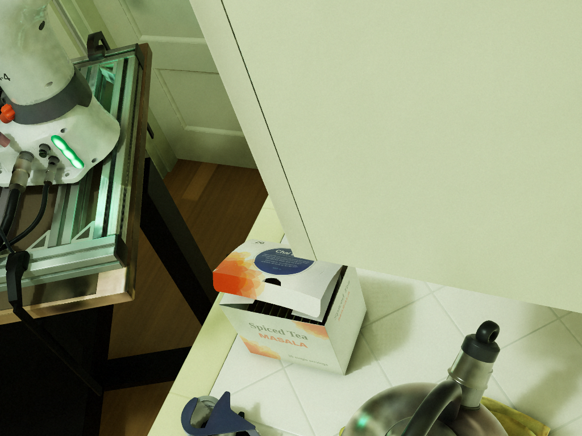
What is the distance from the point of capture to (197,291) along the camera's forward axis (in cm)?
149.1

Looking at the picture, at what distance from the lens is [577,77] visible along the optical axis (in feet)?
1.02

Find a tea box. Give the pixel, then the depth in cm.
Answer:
(323, 314), 76.4 cm

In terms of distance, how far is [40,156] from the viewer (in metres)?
1.09

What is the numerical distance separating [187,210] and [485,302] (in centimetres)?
159.0

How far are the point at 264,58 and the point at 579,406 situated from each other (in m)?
0.58

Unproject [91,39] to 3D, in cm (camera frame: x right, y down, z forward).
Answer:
(-38.7, -34.6, 134.0)

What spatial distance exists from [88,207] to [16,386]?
850 millimetres

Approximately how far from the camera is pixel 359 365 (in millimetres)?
850

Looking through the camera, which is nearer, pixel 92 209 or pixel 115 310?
pixel 92 209

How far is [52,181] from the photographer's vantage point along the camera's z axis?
3.603 ft

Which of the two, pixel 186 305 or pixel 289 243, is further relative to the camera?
pixel 186 305

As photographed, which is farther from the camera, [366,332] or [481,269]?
[366,332]

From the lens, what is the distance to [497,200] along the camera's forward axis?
40.1cm

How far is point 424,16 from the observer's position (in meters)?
0.32

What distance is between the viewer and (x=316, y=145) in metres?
0.42

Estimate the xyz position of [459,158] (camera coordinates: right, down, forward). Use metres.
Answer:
(0.094, -0.033, 0.384)

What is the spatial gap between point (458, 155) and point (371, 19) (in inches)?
3.83
